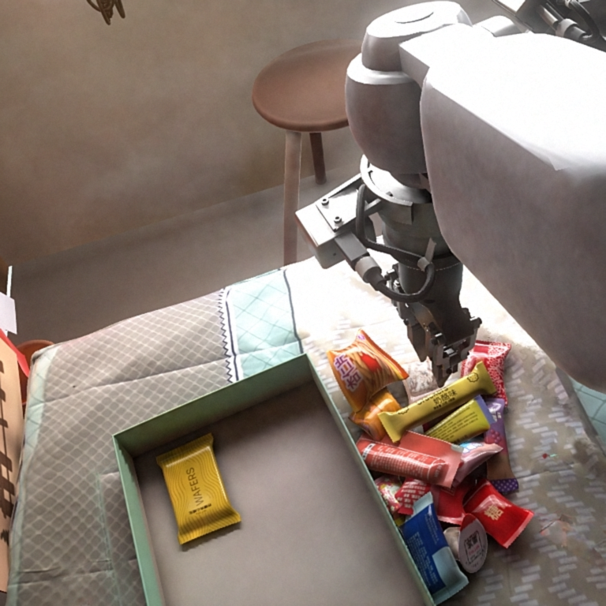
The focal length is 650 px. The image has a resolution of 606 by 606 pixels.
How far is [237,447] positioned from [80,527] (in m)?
0.179

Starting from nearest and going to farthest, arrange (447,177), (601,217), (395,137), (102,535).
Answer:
(601,217) → (447,177) → (395,137) → (102,535)

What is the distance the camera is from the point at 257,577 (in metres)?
0.606

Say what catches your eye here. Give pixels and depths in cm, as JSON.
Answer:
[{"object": "stool", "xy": [282, 96], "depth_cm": 124.7}, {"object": "purple stick packet", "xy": [499, 479], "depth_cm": 62.5}, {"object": "yellow wavy biscuit packet", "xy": [203, 479], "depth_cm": 66.6}, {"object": "long salmon pink packet", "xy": [417, 463], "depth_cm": 62.1}, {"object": "yellow bar packet", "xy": [472, 420], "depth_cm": 65.3}]

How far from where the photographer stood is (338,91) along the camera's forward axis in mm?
1225

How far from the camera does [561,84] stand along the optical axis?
245 millimetres

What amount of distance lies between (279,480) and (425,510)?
15.2cm

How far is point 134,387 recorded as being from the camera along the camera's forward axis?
77.8 cm

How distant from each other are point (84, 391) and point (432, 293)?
0.473 metres

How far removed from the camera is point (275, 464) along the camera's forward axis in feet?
2.220

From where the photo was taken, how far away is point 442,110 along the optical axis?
27.5cm

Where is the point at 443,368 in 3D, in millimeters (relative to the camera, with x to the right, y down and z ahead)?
(117, 55, 546)

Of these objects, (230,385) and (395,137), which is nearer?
(395,137)

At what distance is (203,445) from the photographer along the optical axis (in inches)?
27.29

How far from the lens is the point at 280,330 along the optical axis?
0.789m

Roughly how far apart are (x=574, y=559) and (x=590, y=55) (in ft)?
1.531

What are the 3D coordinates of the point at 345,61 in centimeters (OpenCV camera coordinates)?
(8.3, -47.4, 128.6)
